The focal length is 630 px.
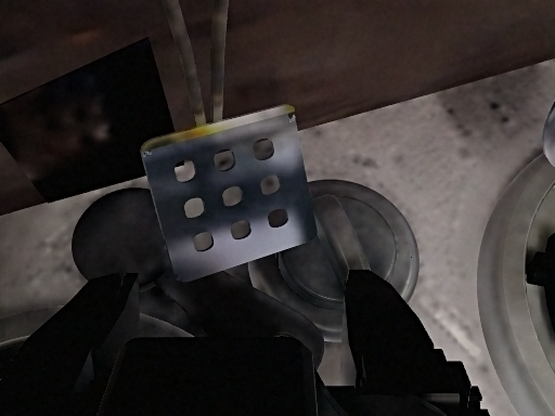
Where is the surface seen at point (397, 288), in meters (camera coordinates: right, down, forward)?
(0.037, 0.025, 0.195)

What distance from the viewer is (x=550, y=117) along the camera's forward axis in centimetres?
13.4

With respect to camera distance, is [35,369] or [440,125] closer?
[35,369]

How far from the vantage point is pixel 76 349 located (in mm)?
125

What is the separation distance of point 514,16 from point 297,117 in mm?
78

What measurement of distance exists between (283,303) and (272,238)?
0.06m

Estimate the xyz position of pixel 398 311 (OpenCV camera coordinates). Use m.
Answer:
(0.027, 0.023, 0.142)

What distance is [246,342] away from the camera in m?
0.09

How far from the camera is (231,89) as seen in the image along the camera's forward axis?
0.626ft

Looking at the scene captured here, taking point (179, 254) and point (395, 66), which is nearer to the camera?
point (179, 254)

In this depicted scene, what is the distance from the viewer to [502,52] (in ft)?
0.74

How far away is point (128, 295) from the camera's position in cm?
14.9

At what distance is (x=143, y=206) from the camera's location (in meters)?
0.20

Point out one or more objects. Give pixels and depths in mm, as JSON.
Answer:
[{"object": "silver slotted spatula", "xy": [199, 153], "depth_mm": 115}]

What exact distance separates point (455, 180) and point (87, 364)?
14.2 centimetres

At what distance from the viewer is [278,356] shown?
0.09 meters

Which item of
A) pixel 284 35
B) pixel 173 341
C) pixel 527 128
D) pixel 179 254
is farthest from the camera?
pixel 527 128

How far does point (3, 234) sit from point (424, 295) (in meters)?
0.14
